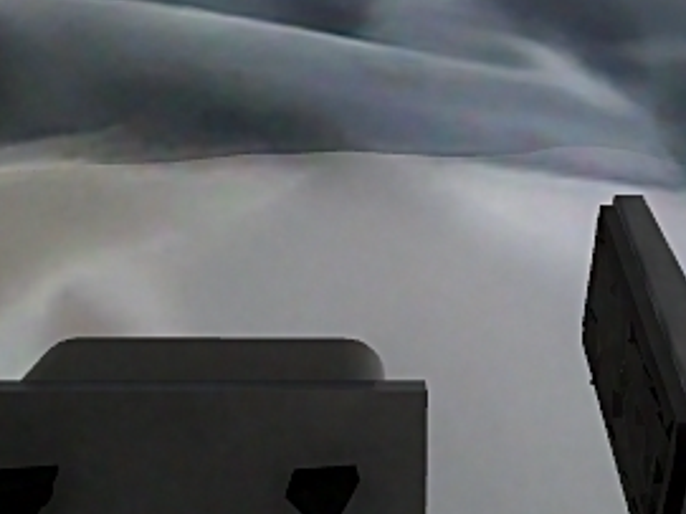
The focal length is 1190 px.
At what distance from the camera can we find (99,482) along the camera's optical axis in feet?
0.215

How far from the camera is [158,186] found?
25.7 cm

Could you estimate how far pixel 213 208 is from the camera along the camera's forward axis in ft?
0.840

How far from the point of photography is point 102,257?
0.251 metres

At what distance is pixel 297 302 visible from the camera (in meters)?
0.252

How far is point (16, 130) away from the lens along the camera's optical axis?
26.5 centimetres

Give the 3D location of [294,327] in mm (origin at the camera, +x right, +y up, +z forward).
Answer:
(-10, -15, 250)

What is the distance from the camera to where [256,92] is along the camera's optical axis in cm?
25.4

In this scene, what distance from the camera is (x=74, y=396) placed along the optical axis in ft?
0.212

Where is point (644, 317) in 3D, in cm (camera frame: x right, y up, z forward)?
(3.5, -0.7, 14.1)

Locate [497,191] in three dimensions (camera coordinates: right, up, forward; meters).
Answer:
(0.033, 0.014, 0.253)

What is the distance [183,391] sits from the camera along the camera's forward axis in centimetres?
6.5
